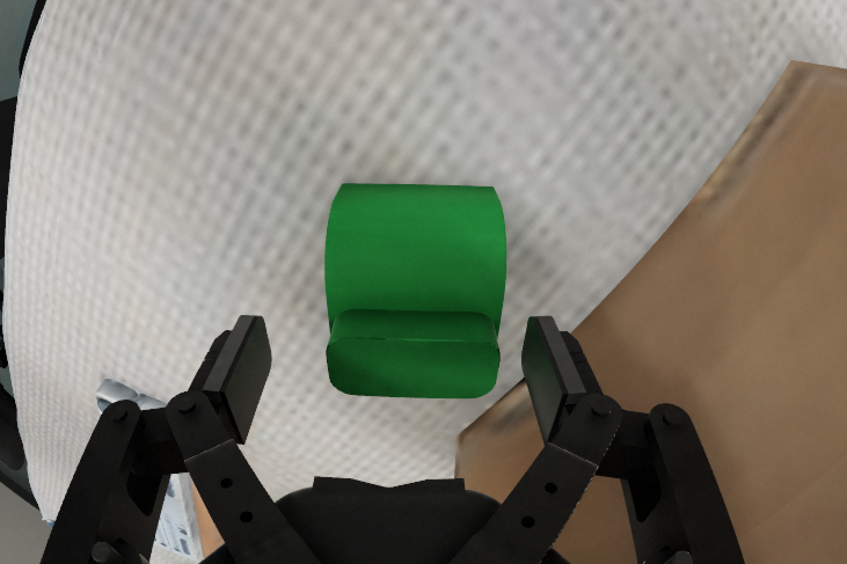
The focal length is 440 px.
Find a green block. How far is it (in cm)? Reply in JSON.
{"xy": [429, 300], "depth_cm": 15.0}
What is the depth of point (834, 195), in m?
0.10
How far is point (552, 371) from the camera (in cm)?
10.9
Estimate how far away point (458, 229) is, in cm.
14.8
